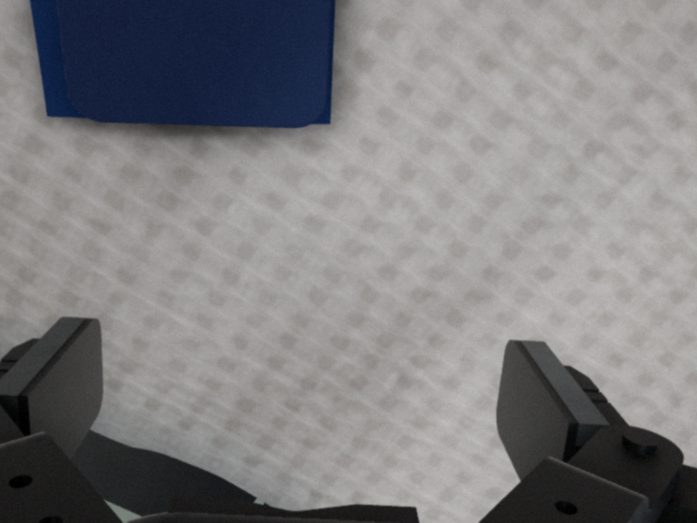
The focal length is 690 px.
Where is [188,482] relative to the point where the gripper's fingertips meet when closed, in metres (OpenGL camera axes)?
(-0.210, -0.282, -0.789)

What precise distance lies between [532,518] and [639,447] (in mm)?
32

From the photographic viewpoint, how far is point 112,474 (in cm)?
93.2

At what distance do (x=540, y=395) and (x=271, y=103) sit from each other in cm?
8.3

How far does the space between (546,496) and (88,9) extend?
5.02 inches

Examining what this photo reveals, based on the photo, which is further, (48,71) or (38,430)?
(48,71)

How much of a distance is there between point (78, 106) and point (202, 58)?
30 millimetres

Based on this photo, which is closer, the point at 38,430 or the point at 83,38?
the point at 38,430

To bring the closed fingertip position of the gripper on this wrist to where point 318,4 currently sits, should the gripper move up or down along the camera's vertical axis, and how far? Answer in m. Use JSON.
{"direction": "up", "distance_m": 0.075}

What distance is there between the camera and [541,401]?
12.4cm

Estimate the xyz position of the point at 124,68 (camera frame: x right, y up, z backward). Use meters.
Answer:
(-0.049, 0.042, -0.148)

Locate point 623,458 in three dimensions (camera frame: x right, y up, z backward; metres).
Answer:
(0.039, -0.028, -0.100)

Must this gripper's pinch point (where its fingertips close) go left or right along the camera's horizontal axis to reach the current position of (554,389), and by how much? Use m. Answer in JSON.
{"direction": "right", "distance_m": 0.046}

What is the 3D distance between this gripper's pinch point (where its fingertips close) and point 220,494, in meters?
0.871

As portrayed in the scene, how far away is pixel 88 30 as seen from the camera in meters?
0.145

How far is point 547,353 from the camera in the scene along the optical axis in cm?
13.7

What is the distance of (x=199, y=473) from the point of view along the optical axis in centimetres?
93.6

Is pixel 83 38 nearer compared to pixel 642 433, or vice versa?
pixel 642 433

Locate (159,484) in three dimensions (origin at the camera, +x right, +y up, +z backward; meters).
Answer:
(-0.261, -0.307, -0.942)

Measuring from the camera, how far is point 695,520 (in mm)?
99

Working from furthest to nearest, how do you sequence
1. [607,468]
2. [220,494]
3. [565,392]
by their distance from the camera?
[220,494] > [565,392] > [607,468]

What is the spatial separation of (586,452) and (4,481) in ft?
0.253

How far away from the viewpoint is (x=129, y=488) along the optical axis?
943mm

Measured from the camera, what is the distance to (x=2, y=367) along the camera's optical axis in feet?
0.404

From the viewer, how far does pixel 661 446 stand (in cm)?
10.4

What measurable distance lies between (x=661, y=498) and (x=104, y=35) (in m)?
0.133

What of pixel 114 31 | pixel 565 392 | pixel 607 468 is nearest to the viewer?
pixel 607 468
